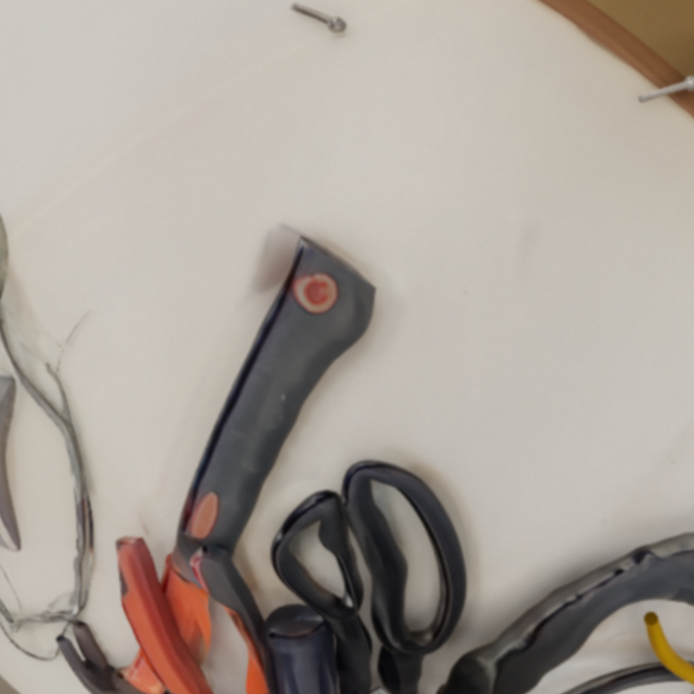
Question: Tell me the distance from the viewpoint to the black handled scissors at pixel (336, 517). (Unit: mm)
Answer: 190 mm

Question: Could you work out the distance between the black handled scissors at pixel (336, 517) and the spot at pixel (354, 522)? (Unit: mm)
Answer: 8 mm

Question: What is the distance between the camera and the spot at pixel (272, 653)? (Unit: mm)
Answer: 186 mm

Question: Checking: how far is the spot at pixel (596, 586) from my camera right now? (Unit: mm)
Answer: 161 mm

Question: What depth does the camera see the spot at pixel (487, 693) at? (Unit: mm)
Answer: 169 mm

Question: distance camera the spot at pixel (379, 580)
(Unit: mm)
Answer: 186 mm

Question: Distance between the spot at pixel (596, 586) and the spot at pixel (272, 653) please
(Unit: mm)
Answer: 130 mm

